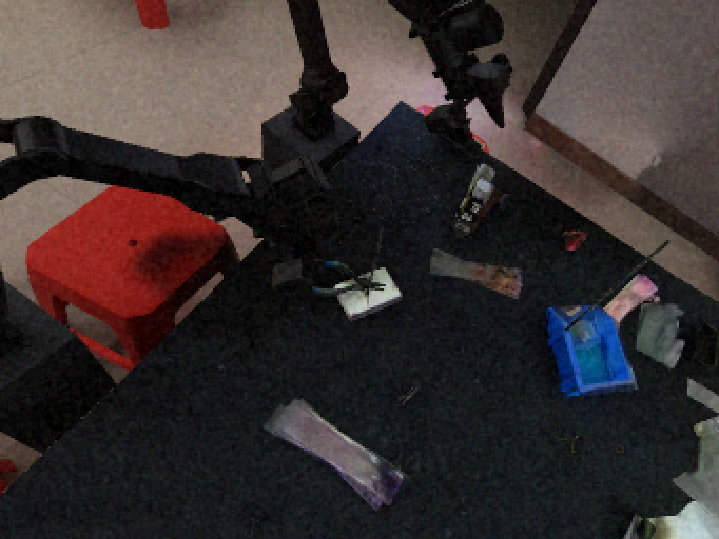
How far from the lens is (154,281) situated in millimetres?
1329

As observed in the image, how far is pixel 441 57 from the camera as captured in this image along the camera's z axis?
30.56 inches

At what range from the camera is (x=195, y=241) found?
138.1cm

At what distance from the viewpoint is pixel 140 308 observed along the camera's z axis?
1.299 m

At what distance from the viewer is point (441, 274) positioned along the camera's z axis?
1055mm

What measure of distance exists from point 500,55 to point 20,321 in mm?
806

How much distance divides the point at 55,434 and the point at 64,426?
0.65 inches

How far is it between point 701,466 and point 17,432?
1179 millimetres

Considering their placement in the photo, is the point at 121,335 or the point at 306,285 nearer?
the point at 306,285

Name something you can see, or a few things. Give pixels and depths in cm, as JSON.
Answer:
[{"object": "blue plastic bin", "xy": [612, 365], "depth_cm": 96.0}, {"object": "flat pinched strip", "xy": [437, 262], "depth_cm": 106.7}]

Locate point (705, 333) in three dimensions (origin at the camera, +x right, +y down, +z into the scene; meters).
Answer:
(0.818, 0.161, 1.046)

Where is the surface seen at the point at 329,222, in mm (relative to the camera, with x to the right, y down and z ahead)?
(-25, -75, 844)

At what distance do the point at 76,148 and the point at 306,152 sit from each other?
568 millimetres

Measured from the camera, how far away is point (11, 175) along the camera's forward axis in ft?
2.017

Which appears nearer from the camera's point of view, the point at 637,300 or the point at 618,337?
the point at 618,337

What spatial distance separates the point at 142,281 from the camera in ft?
4.353

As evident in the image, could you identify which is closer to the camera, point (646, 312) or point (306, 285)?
point (306, 285)

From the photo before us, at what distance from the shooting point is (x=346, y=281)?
1.008 m
